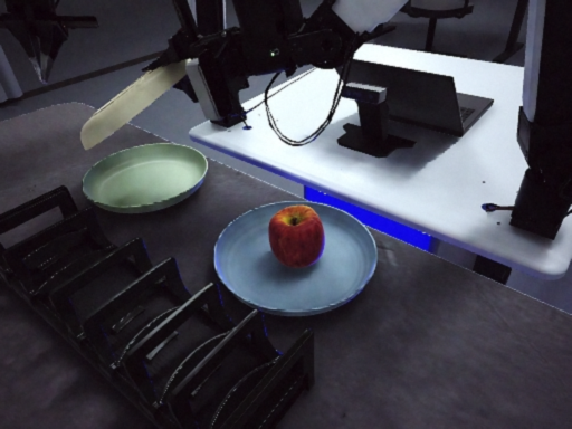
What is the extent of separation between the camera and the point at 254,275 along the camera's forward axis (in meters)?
0.49

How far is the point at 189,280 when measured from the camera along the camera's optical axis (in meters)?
0.50

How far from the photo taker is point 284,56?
47.3 centimetres

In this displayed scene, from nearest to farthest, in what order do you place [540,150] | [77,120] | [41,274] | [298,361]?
1. [298,361]
2. [540,150]
3. [41,274]
4. [77,120]

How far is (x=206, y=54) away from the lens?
0.43 metres

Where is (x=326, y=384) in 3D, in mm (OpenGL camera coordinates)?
(38, -158, -384)

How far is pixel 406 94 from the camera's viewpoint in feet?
2.33

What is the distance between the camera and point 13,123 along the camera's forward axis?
895 millimetres

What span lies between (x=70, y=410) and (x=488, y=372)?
0.39 meters

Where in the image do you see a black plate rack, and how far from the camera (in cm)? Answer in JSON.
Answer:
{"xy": [69, 288], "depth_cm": 39.6}

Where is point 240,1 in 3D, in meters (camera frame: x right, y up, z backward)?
(-0.048, 0.227, -0.441)

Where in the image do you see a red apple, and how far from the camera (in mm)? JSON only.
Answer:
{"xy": [297, 250], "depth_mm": 466}

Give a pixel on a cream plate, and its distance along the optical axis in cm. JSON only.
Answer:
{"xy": [140, 91], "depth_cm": 50.2}

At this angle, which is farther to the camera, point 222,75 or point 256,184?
point 256,184

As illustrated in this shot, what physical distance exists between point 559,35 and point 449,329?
308 mm

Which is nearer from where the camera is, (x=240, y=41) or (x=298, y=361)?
(x=298, y=361)

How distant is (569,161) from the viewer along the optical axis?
1.503ft

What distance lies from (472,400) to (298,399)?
154 millimetres

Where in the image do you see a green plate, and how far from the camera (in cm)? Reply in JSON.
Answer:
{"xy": [141, 172], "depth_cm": 70.0}

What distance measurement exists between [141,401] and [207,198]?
0.34 meters

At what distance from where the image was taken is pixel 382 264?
0.51 m
